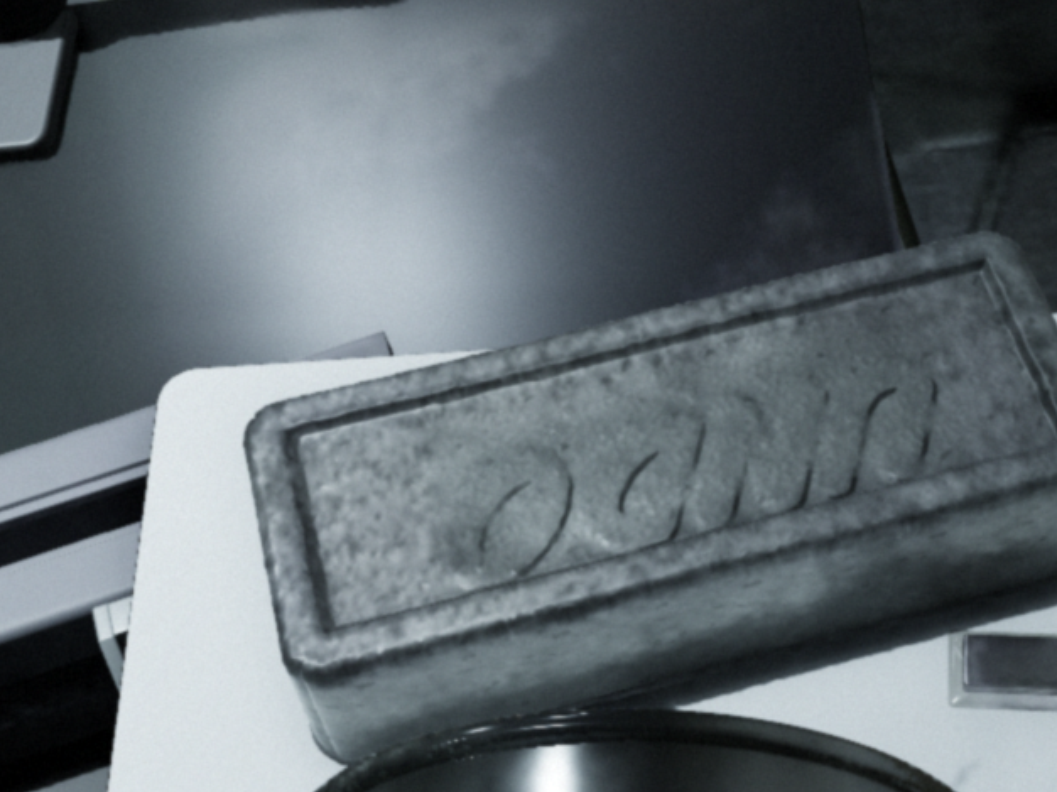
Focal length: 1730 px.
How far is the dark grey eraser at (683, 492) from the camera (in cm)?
27.3
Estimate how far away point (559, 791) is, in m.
0.145
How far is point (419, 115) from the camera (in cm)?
40.8
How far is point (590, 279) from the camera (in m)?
0.380
